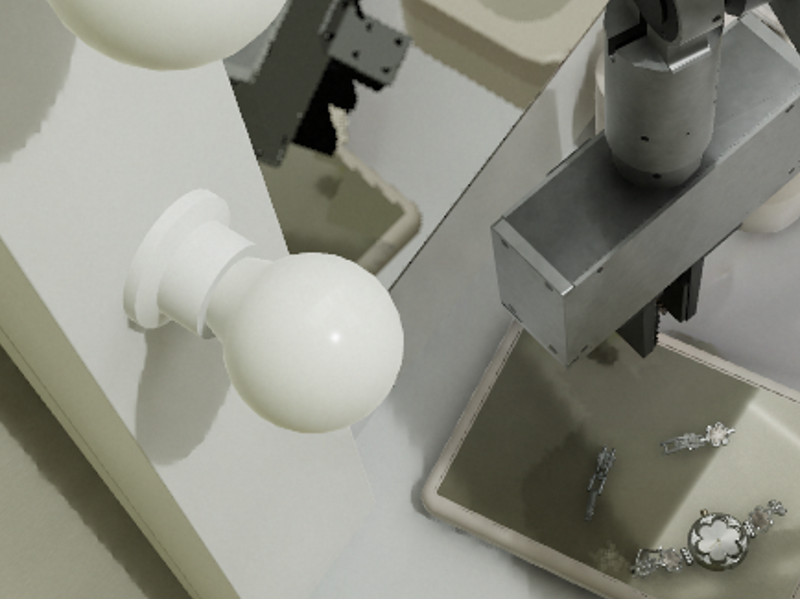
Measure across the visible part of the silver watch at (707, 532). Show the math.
Actual span ≈ 3.1 cm
Endpoints: (704, 508), (713, 571)
Span in pixels = √((713 − 704)² + (571 − 508)²) = 64 px
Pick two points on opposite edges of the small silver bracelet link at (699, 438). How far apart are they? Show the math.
Actual span ≈ 3.6 cm
Endpoints: (663, 448), (735, 430)
Span in pixels = √((735 − 663)² + (448 − 430)²) = 74 px
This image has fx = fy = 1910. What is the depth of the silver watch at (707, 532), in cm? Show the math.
Distance from the camera = focal length × actual span / span in pixels = 1910 × 3.1 / 64 = 92.5 cm
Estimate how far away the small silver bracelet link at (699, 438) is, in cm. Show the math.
Distance from the camera = focal length × actual span / span in pixels = 1910 × 3.6 / 74 = 92.9 cm
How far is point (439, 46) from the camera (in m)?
0.794
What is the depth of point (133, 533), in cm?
87.7
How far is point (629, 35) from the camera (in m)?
0.683
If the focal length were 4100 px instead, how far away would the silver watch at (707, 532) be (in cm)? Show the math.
Distance from the camera = focal length × actual span / span in pixels = 4100 × 3.1 / 64 = 198.6 cm
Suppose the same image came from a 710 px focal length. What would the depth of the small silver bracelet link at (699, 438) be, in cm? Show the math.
Distance from the camera = focal length × actual span / span in pixels = 710 × 3.6 / 74 = 34.5 cm
